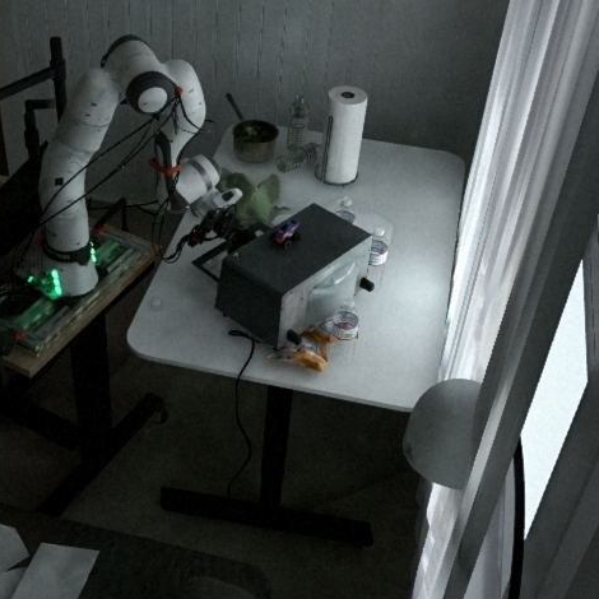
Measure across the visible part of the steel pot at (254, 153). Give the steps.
Real span ≈ 13.5 cm
Edges: (232, 130), (272, 124)
Span in the image = √((272 - 232)² + (130 - 124)²) = 40 px
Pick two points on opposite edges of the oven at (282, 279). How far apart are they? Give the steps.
Real span ≈ 42.8 cm
Edges: (223, 315), (365, 230)
Span in the image = √((365 - 223)² + (315 - 230)²) = 165 px
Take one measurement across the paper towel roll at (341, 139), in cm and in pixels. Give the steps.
Real span ≈ 29.3 cm
Edges: (336, 182), (348, 86)
Span in the image = √((348 - 336)² + (182 - 86)²) = 97 px
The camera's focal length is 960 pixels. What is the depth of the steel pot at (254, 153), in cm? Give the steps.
Distance = focal length × real span / span in the image = 960 × 13.5 / 40 = 324.0 cm
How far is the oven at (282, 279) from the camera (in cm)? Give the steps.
Distance = focal length × real span / span in the image = 960 × 42.8 / 165 = 249.0 cm
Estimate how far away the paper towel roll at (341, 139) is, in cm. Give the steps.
Distance = focal length × real span / span in the image = 960 × 29.3 / 97 = 290.0 cm
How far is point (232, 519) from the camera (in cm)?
294.5
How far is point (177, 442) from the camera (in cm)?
320.5
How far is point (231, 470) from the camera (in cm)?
311.7
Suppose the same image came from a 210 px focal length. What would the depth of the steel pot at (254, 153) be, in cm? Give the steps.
Distance = focal length × real span / span in the image = 210 × 13.5 / 40 = 70.9 cm
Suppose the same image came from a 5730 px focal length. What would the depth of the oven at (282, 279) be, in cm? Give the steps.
Distance = focal length × real span / span in the image = 5730 × 42.8 / 165 = 1486.3 cm
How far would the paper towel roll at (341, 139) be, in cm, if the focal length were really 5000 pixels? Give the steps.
Distance = focal length × real span / span in the image = 5000 × 29.3 / 97 = 1510.3 cm
